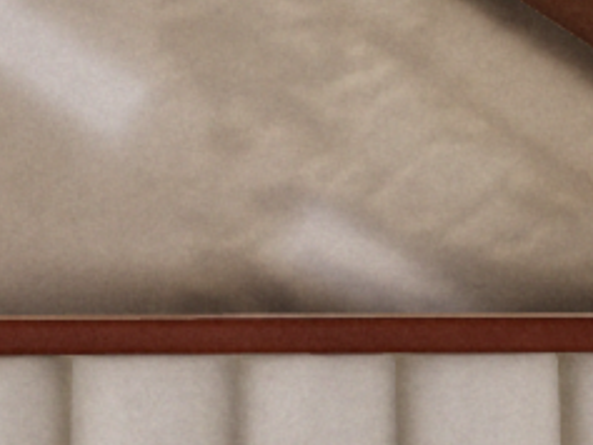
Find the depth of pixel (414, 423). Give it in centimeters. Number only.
10.9
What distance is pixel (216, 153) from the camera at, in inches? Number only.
5.1
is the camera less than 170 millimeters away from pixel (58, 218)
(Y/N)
Y.
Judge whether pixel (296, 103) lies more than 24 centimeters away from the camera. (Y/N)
N.
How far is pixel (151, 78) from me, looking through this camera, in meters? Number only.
0.131
